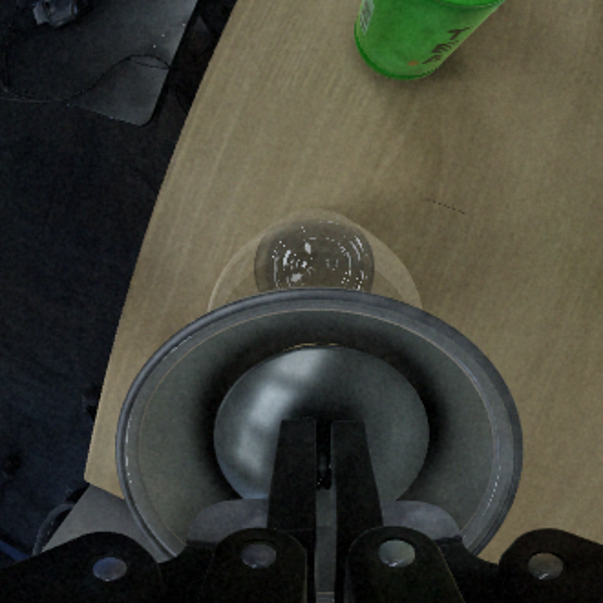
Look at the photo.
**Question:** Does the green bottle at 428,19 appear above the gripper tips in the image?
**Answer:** yes

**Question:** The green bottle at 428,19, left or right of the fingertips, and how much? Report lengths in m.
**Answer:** right by 0.049 m

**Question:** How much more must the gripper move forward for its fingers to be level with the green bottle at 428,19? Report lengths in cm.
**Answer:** approximately 11.0 cm

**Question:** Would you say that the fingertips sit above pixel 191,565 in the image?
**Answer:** yes

